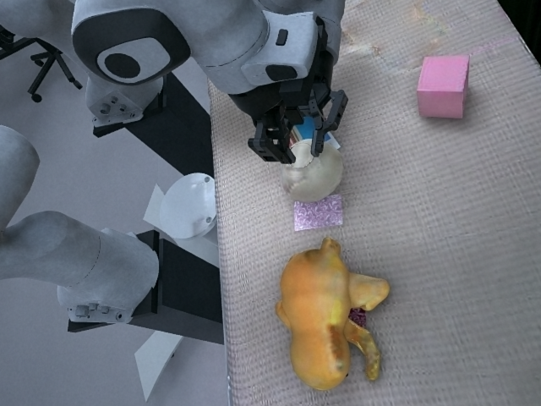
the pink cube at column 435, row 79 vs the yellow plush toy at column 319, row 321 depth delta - 10 cm
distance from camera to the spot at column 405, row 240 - 63 cm
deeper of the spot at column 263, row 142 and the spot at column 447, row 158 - The spot at column 447, row 158
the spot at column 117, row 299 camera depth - 72 cm
